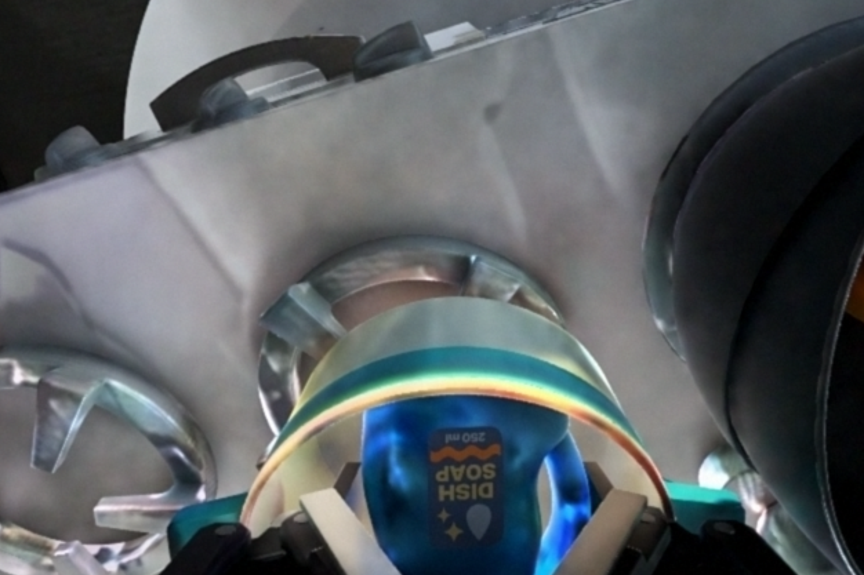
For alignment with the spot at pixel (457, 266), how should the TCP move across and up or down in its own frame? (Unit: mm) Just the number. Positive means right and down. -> (-5, -77)
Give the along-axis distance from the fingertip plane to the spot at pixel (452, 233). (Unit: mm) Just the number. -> 14
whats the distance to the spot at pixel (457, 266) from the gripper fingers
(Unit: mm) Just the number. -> 77
